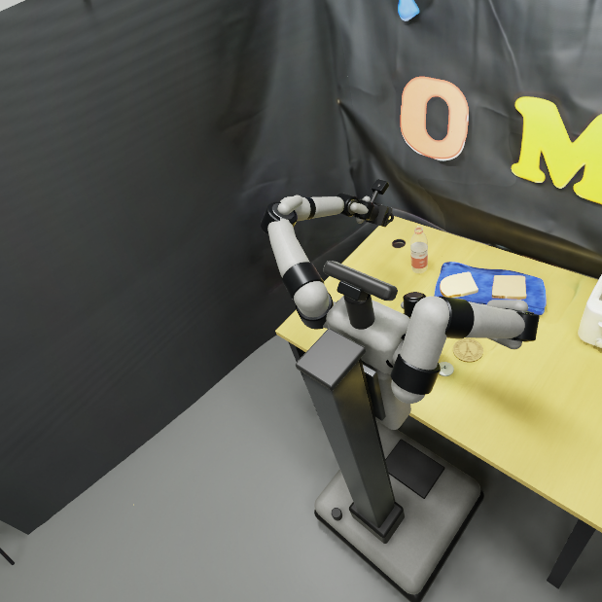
is point <515, 2> nearer to camera compared to the bread slice at <468, 287>
Format: JSON
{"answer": true}
Farther one, the white toaster at <599, 319> or the clear water bottle at <415, 246>? Format: JSON
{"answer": "clear water bottle"}
The blue towel at <537, 298> from the clear water bottle at <415, 246>, distance in metres? No need to be exact. Format: JSON
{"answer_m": 0.4}
Estimate, in the real 3D scene, the distance from the bread slice at <468, 287> to the brown round coaster at <464, 352>. [metres] No need to be exact. Format: JSON
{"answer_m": 0.3}
